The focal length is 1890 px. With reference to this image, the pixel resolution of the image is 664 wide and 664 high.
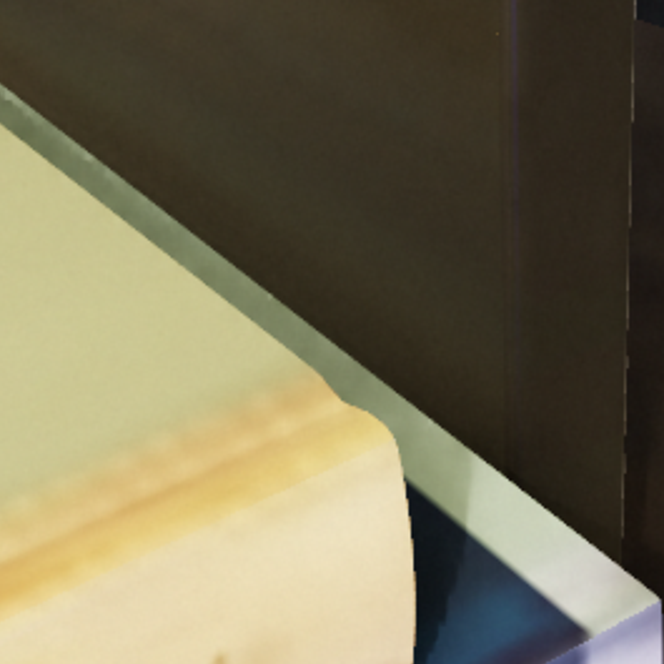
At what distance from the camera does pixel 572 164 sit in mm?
178

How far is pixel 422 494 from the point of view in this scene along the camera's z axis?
0.588 feet

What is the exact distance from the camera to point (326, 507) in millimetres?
140

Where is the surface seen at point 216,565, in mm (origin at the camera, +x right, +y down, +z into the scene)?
(-8, 17, 136)

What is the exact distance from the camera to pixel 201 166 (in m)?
0.228

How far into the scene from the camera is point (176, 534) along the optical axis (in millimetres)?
134

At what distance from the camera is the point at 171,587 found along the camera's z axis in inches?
5.30

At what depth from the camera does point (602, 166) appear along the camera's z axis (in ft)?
0.592

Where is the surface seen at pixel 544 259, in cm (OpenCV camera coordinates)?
(2.1, -0.7, 18.1)

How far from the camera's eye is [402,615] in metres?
0.149

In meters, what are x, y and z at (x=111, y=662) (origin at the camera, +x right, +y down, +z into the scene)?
(-0.015, 0.023, 0.134)

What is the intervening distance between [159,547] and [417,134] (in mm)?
65

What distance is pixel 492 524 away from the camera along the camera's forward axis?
0.175 meters

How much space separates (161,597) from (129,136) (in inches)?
4.66

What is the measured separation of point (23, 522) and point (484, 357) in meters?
0.065
